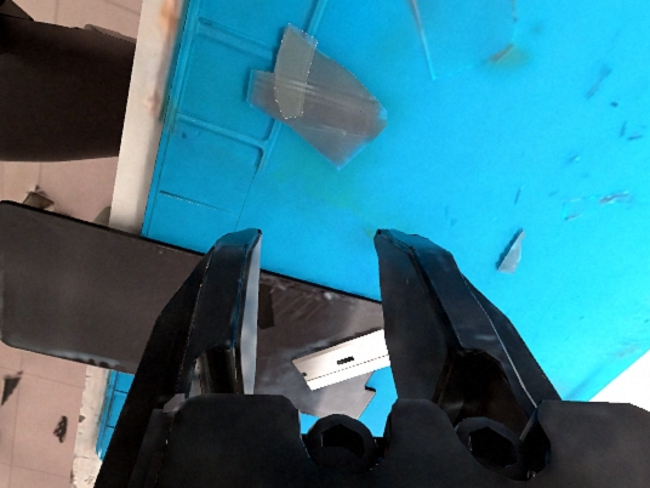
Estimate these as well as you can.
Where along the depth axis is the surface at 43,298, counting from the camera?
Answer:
14.5 cm
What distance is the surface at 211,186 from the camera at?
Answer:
12.9 cm
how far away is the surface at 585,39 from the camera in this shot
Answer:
11.4 cm
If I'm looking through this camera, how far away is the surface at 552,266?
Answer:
15.5 cm
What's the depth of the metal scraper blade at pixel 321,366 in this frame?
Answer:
17.0 cm
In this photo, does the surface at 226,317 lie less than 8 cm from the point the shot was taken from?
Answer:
yep
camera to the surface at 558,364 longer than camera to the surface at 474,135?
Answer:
yep
